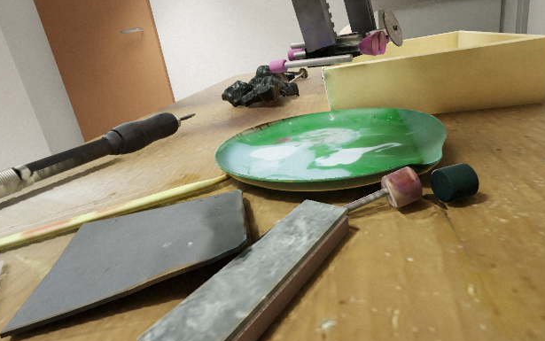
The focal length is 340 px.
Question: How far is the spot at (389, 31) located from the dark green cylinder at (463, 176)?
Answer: 9.2 centimeters

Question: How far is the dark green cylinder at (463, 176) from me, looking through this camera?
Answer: 11.8 centimeters

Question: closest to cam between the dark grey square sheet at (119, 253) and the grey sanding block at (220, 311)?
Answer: The grey sanding block

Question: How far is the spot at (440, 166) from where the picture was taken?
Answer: 15.6 centimeters

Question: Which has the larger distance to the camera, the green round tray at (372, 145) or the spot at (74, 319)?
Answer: The green round tray at (372, 145)

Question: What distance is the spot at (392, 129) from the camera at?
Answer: 21.1 centimeters

